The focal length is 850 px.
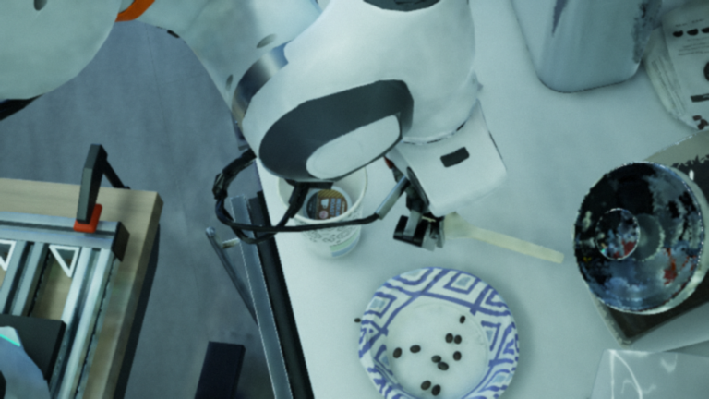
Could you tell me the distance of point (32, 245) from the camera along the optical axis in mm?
1005

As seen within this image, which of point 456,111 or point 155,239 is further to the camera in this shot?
point 155,239

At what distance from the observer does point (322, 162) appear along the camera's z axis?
56.5 centimetres

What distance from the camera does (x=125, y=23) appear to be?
217.0cm

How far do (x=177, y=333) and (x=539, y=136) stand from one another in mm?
1073

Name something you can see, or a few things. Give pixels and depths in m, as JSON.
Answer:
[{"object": "long grey bar", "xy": [283, 376], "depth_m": 0.893}, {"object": "cream utensil", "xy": [450, 232], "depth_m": 0.835}, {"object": "patterned paper bowl", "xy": [486, 332], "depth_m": 0.837}]

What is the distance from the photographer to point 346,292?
2.870 feet

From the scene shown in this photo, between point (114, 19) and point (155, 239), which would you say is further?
point (155, 239)

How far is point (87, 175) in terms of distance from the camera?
988 mm

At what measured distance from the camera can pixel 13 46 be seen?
37.8 cm

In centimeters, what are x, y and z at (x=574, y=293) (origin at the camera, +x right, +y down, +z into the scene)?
(22.3, 9.5, 85.7)

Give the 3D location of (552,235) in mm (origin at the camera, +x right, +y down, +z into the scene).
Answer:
(208, 37, 887)

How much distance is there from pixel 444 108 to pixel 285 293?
0.395 metres

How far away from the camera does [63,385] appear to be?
914 millimetres

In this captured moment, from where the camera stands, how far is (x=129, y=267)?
3.318ft

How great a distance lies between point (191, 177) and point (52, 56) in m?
1.570

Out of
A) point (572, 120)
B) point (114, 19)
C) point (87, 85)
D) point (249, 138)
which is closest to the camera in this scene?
point (114, 19)

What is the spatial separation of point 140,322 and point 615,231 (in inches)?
24.49
